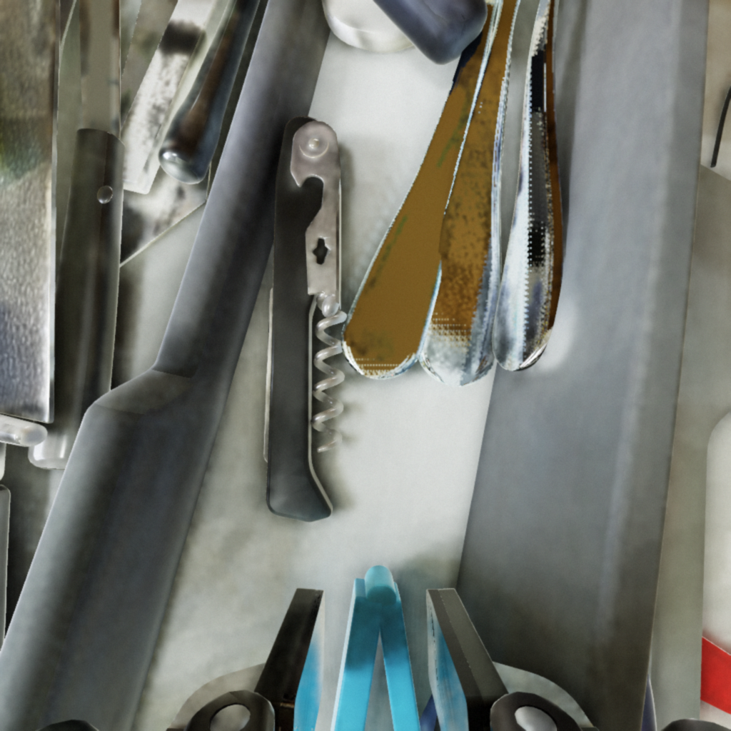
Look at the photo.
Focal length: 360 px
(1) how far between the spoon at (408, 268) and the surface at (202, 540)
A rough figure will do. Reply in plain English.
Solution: Best guess: 0.11m.
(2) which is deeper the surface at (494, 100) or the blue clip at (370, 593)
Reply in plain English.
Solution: Farther: the surface at (494, 100)
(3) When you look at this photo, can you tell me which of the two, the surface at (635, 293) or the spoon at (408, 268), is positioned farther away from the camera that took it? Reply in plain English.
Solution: The spoon at (408, 268) is deeper.
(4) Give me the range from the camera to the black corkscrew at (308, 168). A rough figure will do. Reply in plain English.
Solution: Approximately 0.11m.
